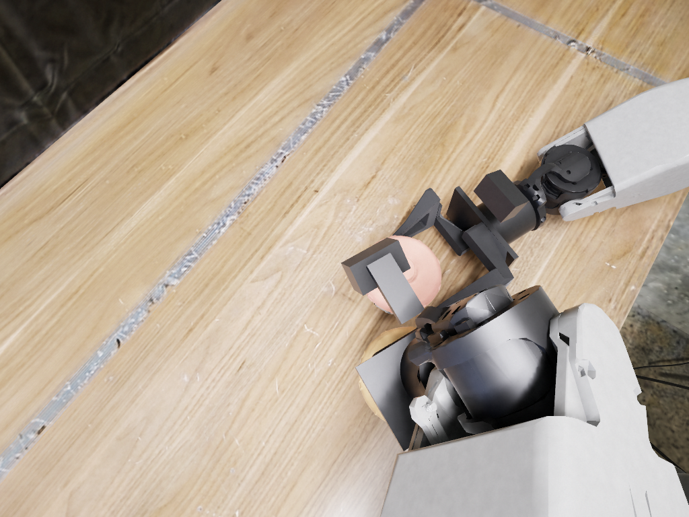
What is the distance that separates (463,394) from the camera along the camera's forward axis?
21.0cm

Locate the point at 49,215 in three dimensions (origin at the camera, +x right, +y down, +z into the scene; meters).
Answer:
(-0.375, -0.054, 0.589)

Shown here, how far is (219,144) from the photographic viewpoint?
635 millimetres

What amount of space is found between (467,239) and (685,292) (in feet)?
3.80

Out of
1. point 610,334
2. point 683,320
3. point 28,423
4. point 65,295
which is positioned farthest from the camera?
point 683,320

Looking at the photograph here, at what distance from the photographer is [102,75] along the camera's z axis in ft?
2.09

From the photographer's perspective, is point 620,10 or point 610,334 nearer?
point 610,334

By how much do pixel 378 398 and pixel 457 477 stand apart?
0.523 feet

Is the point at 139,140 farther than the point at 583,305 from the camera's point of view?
Yes

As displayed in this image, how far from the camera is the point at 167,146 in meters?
0.63

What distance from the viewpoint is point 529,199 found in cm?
51.3

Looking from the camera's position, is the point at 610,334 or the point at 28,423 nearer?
the point at 610,334

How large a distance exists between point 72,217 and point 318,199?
0.31m

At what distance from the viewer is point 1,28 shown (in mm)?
494

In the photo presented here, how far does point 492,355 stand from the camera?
0.19m

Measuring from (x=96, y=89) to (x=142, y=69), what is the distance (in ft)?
0.25

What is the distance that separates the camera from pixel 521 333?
0.19 metres

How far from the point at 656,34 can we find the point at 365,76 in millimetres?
470

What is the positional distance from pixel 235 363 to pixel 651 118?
51.3cm

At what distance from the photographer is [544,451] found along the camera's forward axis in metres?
0.14

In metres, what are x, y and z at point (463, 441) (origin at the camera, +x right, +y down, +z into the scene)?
(0.045, 0.070, 0.176)

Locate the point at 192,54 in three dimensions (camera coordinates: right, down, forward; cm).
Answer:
(-22.8, -30.6, 69.7)

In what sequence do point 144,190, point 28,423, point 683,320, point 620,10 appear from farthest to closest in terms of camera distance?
point 683,320
point 620,10
point 144,190
point 28,423
